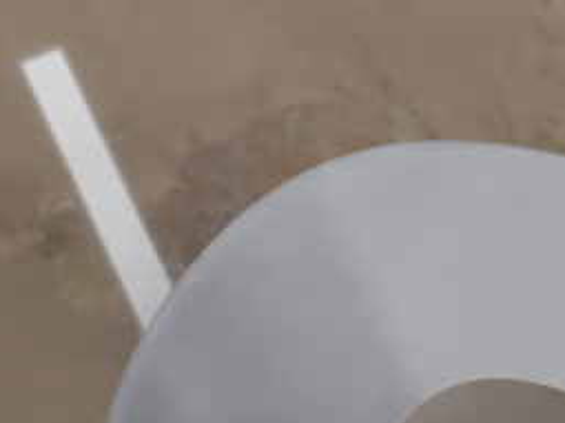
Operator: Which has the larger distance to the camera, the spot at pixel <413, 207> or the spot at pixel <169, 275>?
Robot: spot at pixel <169, 275>
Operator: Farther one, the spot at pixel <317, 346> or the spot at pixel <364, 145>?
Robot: spot at pixel <364, 145>
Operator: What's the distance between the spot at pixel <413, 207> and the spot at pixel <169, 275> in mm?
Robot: 129
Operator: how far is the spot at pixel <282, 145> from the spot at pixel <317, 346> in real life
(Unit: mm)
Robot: 148
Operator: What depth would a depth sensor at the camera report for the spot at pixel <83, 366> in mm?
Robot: 256
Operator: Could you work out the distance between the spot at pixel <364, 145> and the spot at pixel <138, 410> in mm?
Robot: 161
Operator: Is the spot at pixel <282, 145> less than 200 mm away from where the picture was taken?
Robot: No.
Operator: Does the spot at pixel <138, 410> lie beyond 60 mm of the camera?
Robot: Yes.
